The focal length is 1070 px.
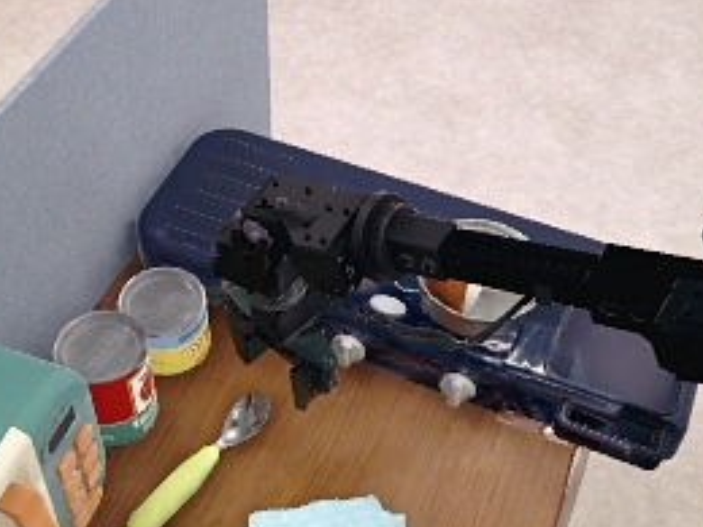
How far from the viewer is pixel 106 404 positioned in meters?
0.77

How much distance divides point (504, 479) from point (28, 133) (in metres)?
0.43

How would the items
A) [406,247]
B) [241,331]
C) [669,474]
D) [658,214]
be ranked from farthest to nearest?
[658,214] → [669,474] → [241,331] → [406,247]

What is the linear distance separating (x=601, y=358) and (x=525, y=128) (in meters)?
1.25

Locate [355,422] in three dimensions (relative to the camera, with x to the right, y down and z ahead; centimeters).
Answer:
(0.3, 12.3, 83.8)

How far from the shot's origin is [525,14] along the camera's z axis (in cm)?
229.5

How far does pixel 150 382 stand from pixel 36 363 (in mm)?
128

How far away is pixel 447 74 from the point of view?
7.088 ft

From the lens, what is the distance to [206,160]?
3.134ft

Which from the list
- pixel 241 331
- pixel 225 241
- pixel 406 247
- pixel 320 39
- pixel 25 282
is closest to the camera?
pixel 406 247

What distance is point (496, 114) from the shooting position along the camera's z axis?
2.09 metres

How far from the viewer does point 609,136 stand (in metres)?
2.06

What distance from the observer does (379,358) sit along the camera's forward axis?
2.809 feet

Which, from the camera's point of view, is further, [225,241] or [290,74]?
[290,74]

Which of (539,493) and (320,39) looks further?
(320,39)

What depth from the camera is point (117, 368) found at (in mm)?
768

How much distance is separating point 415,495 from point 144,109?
0.38 metres

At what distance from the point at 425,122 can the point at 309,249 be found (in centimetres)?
152.6

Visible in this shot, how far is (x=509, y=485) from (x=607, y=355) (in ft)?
0.46

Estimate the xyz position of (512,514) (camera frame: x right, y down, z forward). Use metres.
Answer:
(0.116, 0.181, 0.794)

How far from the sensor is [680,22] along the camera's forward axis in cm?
229.2

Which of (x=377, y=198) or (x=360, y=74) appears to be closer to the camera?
(x=377, y=198)

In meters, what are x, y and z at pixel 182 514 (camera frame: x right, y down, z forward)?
(-0.123, 0.181, 0.783)
